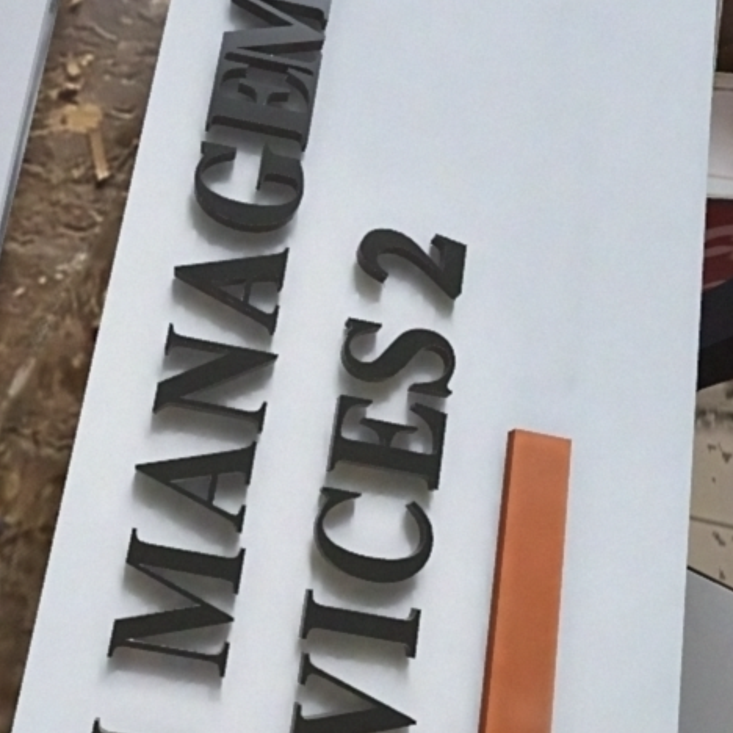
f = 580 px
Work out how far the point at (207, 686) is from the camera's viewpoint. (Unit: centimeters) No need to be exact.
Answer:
Maybe 10 centimeters.
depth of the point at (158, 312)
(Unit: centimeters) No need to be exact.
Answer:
The camera is 12 centimeters from the point at (158, 312).
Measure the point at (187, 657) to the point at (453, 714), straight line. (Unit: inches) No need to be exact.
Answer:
Just about 2 inches.
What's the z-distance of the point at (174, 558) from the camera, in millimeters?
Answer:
Roughly 101 millimeters from the viewpoint.
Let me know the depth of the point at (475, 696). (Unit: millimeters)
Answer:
114 millimeters or so.
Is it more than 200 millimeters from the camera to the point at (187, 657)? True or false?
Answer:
false
